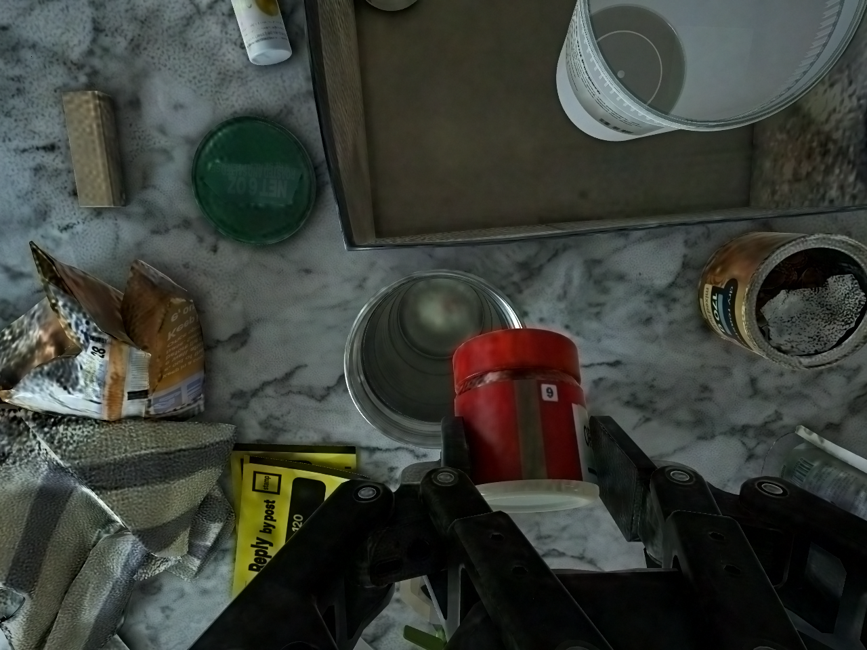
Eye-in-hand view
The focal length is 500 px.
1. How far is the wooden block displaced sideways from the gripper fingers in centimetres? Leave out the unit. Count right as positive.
-26.2
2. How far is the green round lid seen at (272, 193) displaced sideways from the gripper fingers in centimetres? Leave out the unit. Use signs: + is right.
-14.0
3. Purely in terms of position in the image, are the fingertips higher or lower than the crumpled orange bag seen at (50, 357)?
lower
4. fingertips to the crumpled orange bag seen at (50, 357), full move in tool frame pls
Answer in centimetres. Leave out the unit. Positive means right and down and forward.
-29.5, 2.7, 19.1
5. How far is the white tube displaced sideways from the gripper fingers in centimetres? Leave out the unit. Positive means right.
-12.9
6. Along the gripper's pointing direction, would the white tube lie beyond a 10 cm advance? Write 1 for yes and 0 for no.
1
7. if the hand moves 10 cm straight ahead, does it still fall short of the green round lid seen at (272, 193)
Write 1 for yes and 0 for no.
1
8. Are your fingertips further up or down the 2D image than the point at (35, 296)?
down
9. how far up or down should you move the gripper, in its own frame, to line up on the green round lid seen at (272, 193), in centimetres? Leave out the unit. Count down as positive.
-8.5
